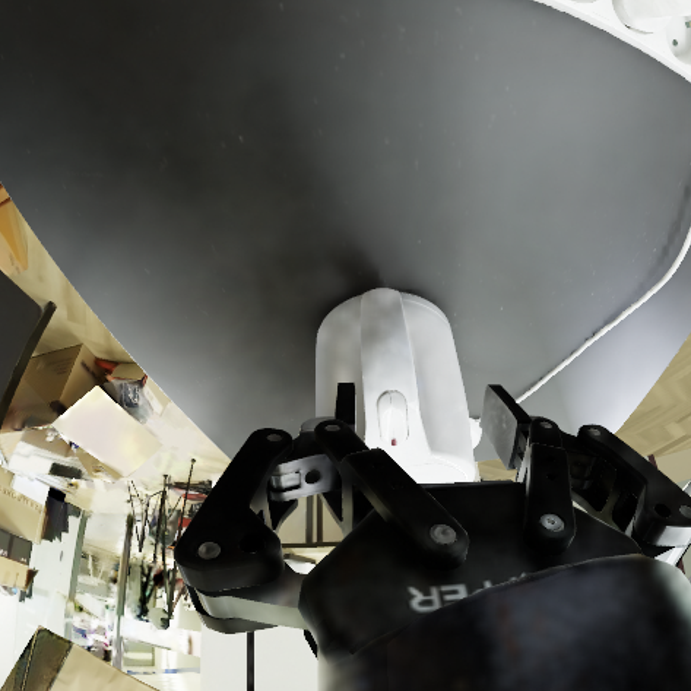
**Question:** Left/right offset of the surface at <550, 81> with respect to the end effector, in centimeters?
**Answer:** For the surface at <550, 81>: 10 centimeters to the right.

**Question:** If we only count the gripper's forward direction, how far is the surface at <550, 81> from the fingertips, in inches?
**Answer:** 3 inches from the fingertips.

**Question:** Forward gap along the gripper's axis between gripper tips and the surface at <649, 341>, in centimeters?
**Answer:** Estimated 21 centimeters.

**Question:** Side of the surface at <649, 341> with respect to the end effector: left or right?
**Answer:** Right, as far as I can tell.

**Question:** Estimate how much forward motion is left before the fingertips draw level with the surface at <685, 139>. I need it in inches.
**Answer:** Around 3 inches to go.

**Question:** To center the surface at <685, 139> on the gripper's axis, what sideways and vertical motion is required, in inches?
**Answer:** The in-plane displacement from the gripper axis to the surface at <685, 139> amounts to 9 inches to the right and 7 inches up.

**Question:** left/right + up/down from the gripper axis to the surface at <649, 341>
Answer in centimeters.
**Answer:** Aligning the claw with the surface at <649, 341> in the tool frame takes 34 centimeters to the right and 3 centimeters down.

